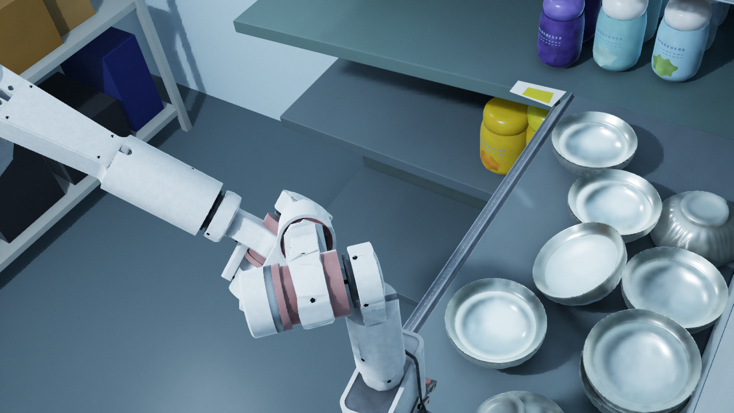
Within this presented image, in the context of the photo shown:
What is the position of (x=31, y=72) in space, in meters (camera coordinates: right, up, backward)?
(-1.015, 0.405, -2.212)

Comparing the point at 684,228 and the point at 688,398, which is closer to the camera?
the point at 688,398

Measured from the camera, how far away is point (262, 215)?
250.9cm

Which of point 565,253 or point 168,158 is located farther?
point 565,253

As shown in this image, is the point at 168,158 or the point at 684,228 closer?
the point at 168,158

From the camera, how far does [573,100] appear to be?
1160 millimetres

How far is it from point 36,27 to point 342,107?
3.269 ft

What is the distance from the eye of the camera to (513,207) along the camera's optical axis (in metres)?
1.02

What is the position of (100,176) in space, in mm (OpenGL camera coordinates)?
(-289, 32, -790)

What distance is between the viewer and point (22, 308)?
2346 mm

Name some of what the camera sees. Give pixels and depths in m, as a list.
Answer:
- light blue container (616, 56): 1.299 m
- steel bowl (600, 193): 0.987 m
- purple bottle (567, 43): 1.307 m

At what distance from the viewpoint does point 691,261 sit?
878 mm

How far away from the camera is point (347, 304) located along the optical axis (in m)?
0.48

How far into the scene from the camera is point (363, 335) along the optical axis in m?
0.52

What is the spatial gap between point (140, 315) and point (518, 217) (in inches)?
62.84

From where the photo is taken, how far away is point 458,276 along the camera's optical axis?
954 mm

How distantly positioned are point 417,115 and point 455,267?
995 mm

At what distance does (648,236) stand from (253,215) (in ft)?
1.70
